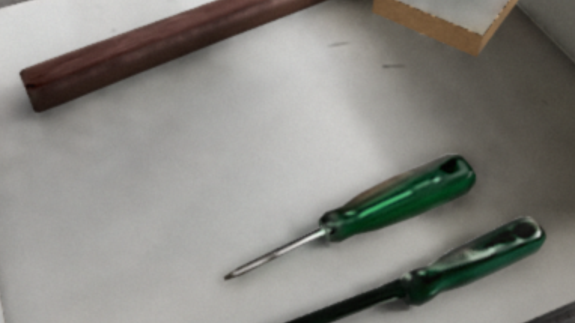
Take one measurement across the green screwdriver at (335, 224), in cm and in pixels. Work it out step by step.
Physical size ≈ 15.4 cm
Endpoints: (257, 257), (472, 168)
Size in pixels = √((472 - 257)² + (257 - 168)²) = 233 px
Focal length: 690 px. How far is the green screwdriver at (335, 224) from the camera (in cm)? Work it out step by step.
Depth = focal length × physical size / size in pixels = 690 × 15.4 / 233 = 45.6 cm
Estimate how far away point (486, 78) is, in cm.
54.2
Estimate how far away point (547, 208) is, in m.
0.47
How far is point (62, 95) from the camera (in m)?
0.53
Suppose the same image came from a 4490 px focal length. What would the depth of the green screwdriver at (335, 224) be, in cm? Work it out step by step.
Depth = focal length × physical size / size in pixels = 4490 × 15.4 / 233 = 296.8 cm
